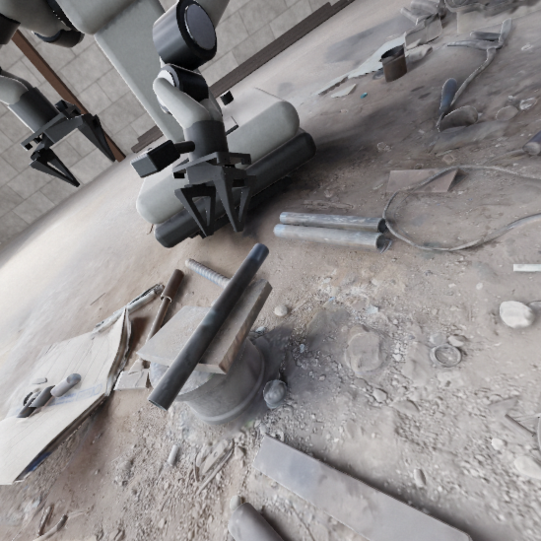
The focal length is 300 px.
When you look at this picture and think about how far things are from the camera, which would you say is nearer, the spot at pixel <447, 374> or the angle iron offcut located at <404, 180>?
The spot at pixel <447, 374> is closer.

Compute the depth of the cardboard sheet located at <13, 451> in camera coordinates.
About 53.5cm from the camera.

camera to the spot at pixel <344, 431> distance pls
It's 34.5cm away.

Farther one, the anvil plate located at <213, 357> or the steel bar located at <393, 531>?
The anvil plate is farther.

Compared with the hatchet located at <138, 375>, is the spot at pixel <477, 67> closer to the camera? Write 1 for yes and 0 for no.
0

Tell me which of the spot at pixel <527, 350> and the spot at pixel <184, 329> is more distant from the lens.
I think the spot at pixel <184, 329>.

